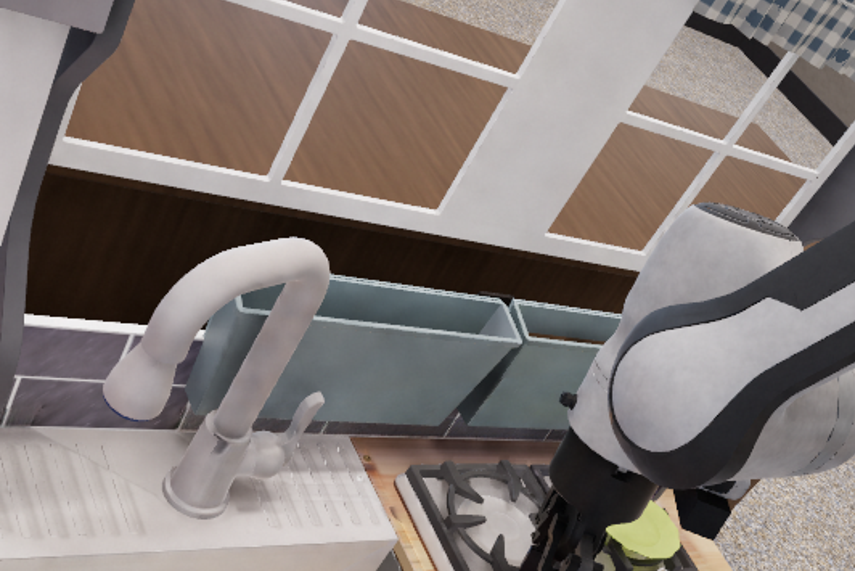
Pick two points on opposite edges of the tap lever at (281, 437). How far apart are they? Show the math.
True span ≈ 6.7 cm
Edges: (255, 461), (324, 401)
Span in the image = √((324 − 255)² + (461 − 401)²) = 91 px
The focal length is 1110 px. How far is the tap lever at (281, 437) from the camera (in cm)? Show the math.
Distance = focal length × true span ÷ span in the image = 1110 × 6.7 ÷ 91 = 81.7 cm
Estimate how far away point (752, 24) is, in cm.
78.6
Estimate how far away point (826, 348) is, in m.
0.539
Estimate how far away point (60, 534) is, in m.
0.734
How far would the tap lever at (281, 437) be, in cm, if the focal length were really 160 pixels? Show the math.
Distance = focal length × true span ÷ span in the image = 160 × 6.7 ÷ 91 = 11.8 cm
